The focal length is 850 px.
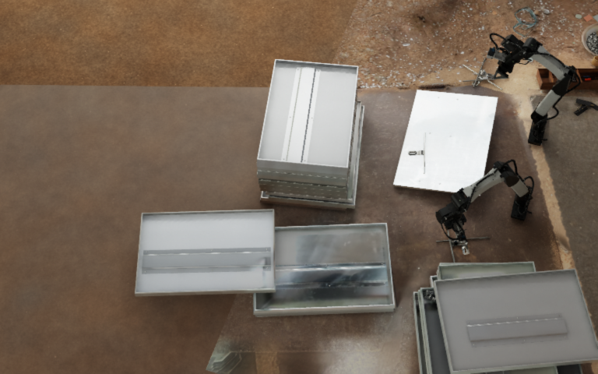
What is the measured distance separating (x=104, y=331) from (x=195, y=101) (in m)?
1.364

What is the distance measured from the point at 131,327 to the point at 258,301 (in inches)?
22.88

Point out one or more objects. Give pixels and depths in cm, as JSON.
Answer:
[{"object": "silver metal panel", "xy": [467, 152], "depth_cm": 425.0}]

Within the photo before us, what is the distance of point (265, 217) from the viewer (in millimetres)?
4009

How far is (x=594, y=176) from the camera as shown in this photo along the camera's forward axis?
4.247 meters

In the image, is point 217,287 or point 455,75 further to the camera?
point 455,75

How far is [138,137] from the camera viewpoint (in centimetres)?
442.4

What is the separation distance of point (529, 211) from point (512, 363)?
885 millimetres

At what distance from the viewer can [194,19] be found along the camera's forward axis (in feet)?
16.056

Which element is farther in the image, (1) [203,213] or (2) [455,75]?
(2) [455,75]

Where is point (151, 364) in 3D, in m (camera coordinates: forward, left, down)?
(3.730, 0.645, 0.774)

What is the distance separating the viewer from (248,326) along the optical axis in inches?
150.72

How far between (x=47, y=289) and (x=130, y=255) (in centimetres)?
40.3

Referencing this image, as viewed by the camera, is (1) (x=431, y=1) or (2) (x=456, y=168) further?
(1) (x=431, y=1)

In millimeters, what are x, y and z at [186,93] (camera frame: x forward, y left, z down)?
(4589, 605, -505)

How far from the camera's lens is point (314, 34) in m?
4.822

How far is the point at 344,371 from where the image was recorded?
370.7 centimetres

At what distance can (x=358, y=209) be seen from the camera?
4.164m
